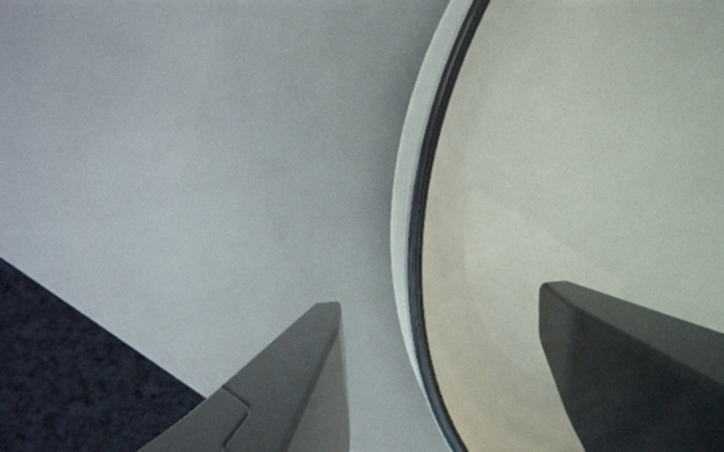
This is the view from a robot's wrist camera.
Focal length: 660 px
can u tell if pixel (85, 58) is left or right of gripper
Left!
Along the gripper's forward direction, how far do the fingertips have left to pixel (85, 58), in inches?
Pixel (85, 58): 1.1 inches.
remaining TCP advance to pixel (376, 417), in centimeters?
Something like 4.6 centimeters.
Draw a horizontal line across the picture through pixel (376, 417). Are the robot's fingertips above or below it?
The robot's fingertips appear above pixel (376, 417) in the picture.
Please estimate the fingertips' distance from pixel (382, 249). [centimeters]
About 4.8 centimeters straight-line.
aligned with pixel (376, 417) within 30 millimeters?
no
